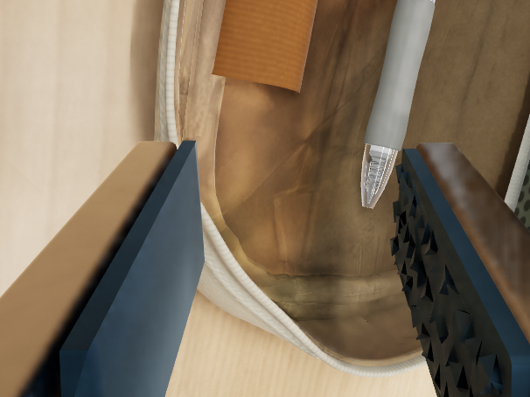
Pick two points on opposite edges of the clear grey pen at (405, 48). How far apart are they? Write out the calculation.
Physical span ≈ 1.0 cm
Edges: (387, 44), (423, 53)
Span in pixels = √((423 − 387)² + (53 − 44)²) = 37 px
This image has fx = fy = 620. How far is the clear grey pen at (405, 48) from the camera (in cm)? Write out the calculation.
Distance = focal length × physical span / span in pixels = 620 × 1.0 / 37 = 16.8 cm
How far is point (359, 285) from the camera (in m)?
0.19
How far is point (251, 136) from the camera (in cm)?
15.8
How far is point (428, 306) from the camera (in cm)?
7.3
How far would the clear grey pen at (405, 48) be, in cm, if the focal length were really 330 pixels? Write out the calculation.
Distance = focal length × physical span / span in pixels = 330 × 1.0 / 37 = 8.9 cm
